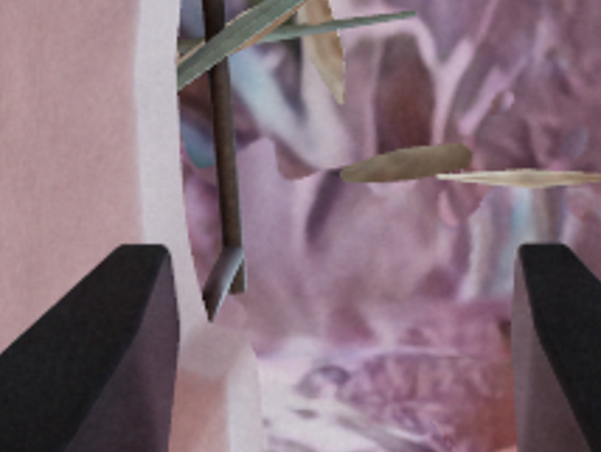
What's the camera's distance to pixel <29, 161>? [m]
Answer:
0.239
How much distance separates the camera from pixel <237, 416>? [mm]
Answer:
332
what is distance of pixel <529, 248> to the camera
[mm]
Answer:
104
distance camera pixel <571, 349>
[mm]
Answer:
90
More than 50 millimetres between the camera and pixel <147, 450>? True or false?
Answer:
true
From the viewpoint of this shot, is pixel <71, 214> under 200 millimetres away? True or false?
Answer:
false
